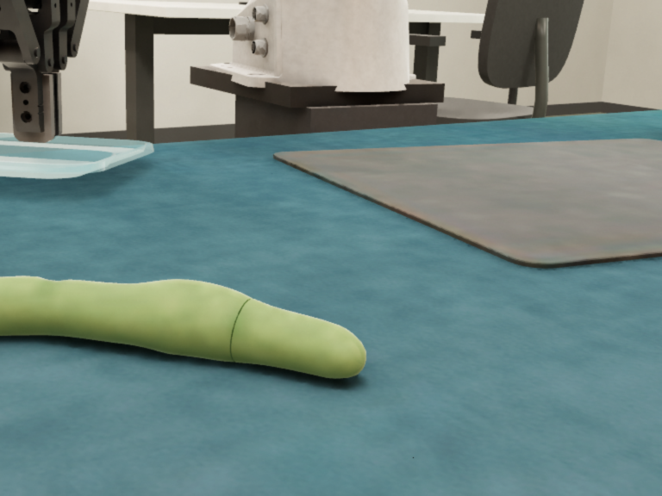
the clear plastic container near (9, 155) depth (from camera) - 508 mm
d_depth(the gray mat near (560, 222), pixel (284, 289)) - 100 mm
camera-to-pixel (72, 218) distance - 388 mm
pixel (348, 196) depth estimate - 453 mm
distance from camera to pixel (258, 430) - 209 mm
range to pixel (584, 287) - 326 mm
